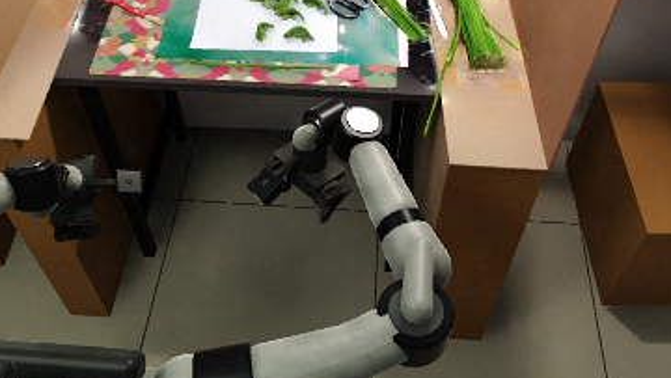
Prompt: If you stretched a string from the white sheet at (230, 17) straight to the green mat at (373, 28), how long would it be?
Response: 31 cm.

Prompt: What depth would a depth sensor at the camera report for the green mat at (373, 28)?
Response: 149 cm.

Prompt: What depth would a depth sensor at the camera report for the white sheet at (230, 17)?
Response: 151 cm.

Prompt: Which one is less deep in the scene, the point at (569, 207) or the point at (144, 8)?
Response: The point at (144, 8).

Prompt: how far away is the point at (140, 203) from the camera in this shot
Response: 191 cm.

